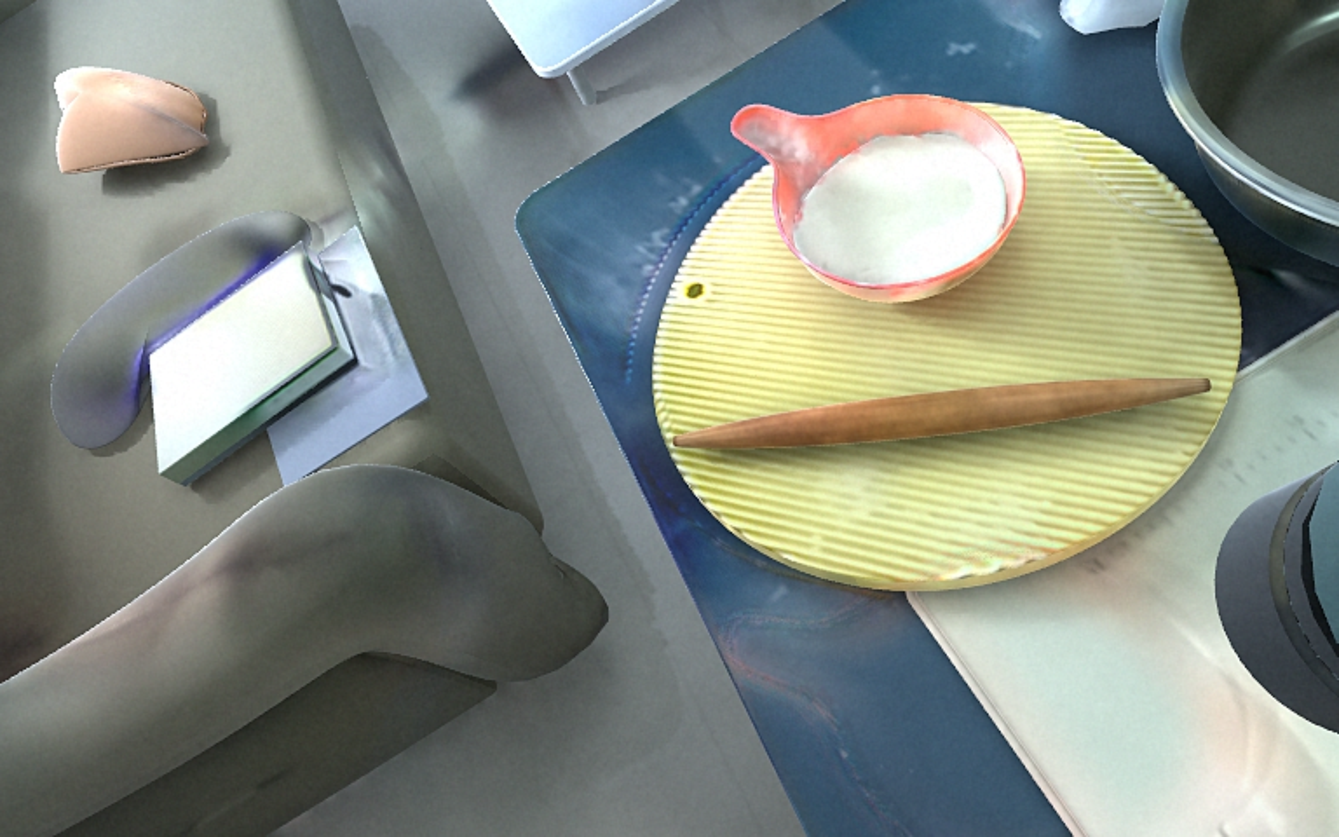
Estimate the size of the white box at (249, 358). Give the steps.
Real size ≈ 31.9 cm
Opposite edges: (155, 427), (334, 298)
Apparent size = √((334 − 155)² + (427 − 298)²) = 221 px
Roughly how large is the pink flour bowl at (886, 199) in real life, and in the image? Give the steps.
Real size ≈ 17.2 cm
Opposite edges: (772, 207), (1024, 189)
Apparent size = √((1024 − 772)² + (207 − 189)²) = 253 px
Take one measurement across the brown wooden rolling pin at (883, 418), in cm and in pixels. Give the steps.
Real size ≈ 33.7 cm
Opposite edges: (673, 441), (1211, 384)
Apparent size = √((1211 − 673)² + (441 − 384)²) = 541 px
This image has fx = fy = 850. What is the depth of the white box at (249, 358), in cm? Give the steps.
Distance = focal length × real size / apparent size = 850 × 31.9 / 221 = 122.7 cm
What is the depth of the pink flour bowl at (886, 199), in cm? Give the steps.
Distance = focal length × real size / apparent size = 850 × 17.2 / 253 = 57.8 cm
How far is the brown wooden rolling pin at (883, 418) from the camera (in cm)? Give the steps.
Distance = focal length × real size / apparent size = 850 × 33.7 / 541 = 52.9 cm
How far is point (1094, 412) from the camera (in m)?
0.522
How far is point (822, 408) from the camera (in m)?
0.573
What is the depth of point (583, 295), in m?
0.751
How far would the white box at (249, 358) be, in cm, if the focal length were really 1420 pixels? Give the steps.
Distance = focal length × real size / apparent size = 1420 × 31.9 / 221 = 205.0 cm
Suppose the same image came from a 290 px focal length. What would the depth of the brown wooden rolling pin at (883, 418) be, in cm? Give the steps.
Distance = focal length × real size / apparent size = 290 × 33.7 / 541 = 18.1 cm
